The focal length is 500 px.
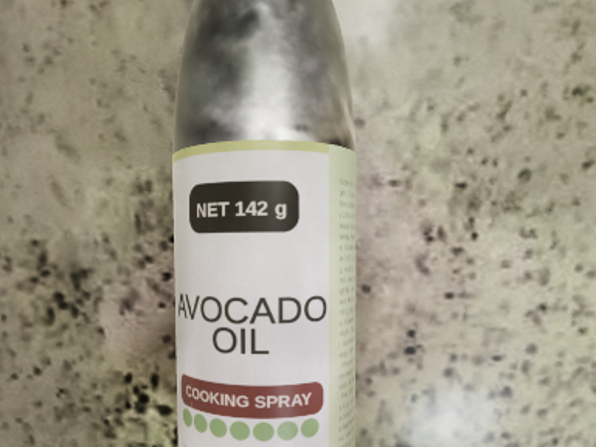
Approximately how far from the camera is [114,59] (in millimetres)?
170

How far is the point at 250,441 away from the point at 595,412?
13.6cm

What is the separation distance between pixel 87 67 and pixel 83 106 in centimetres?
1.3

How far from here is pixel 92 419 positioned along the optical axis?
6.82 inches

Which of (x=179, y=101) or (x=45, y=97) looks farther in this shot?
(x=45, y=97)

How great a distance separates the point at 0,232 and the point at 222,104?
0.336ft

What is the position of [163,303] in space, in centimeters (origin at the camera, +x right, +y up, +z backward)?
(-4.8, -2.9, -17.3)

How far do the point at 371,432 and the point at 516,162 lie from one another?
0.108m

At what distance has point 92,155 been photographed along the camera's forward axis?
6.72 inches

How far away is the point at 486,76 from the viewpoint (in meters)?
0.176

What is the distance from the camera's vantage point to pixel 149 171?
172 mm

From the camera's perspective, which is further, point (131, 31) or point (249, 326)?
point (131, 31)

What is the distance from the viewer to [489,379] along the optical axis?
17.9cm

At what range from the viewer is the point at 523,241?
178mm

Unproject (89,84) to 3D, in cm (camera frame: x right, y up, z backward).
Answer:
(-7.0, 4.6, -17.0)

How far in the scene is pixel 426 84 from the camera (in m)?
0.175

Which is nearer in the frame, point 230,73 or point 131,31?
point 230,73
